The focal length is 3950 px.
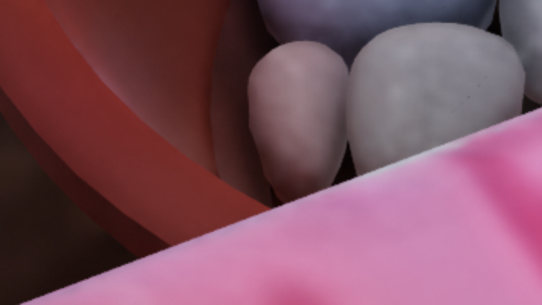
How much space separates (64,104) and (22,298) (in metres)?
0.103

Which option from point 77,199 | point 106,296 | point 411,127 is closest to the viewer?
point 106,296

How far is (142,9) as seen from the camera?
70.5 centimetres

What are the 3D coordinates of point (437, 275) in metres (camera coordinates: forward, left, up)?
(0.303, -0.013, -0.009)

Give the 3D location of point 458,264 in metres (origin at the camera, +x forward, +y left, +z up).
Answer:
(0.304, -0.014, -0.009)

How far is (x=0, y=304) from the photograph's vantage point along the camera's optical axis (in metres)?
0.720

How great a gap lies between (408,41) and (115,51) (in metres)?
0.058

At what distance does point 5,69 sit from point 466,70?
105mm

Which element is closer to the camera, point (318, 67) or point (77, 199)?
point (77, 199)

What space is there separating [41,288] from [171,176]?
0.116 meters

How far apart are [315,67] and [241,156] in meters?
0.021

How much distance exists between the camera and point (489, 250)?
0.999 feet

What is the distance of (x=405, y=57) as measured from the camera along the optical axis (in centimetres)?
70.4

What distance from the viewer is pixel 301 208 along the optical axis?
31.1 centimetres

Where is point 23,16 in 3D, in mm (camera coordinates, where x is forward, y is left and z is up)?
(638, 40, 22)

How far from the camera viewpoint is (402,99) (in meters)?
0.699

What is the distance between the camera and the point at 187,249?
1.016ft

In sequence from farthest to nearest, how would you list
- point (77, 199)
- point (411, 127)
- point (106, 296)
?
point (411, 127) → point (77, 199) → point (106, 296)

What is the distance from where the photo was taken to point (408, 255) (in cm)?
30.5

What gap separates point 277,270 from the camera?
30.5cm

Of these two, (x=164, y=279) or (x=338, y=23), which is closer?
(x=164, y=279)
